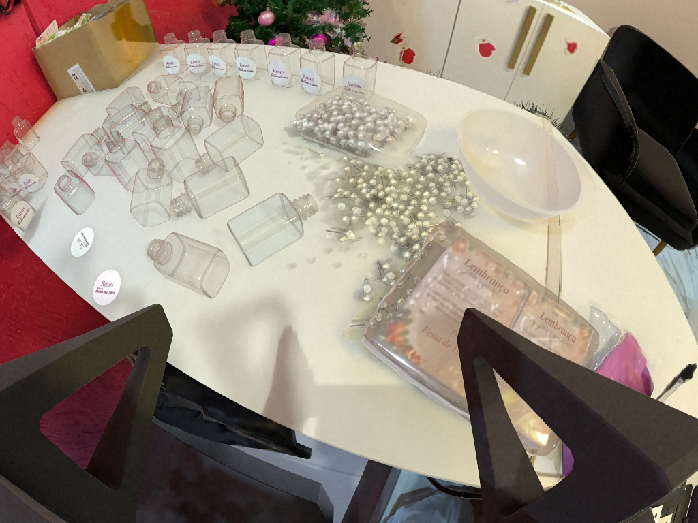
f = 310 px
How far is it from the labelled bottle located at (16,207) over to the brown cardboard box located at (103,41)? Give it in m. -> 0.256 m
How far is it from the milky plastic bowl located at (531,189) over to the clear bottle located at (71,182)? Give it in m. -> 0.423 m
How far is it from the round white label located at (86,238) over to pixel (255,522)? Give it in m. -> 0.708 m
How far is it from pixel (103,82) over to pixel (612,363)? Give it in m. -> 0.678 m
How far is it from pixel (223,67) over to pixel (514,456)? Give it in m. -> 0.410 m
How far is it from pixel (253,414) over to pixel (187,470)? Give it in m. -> 0.508 m
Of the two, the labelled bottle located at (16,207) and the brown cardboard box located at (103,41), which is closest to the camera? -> The labelled bottle
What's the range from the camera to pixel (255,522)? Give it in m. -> 0.523 m
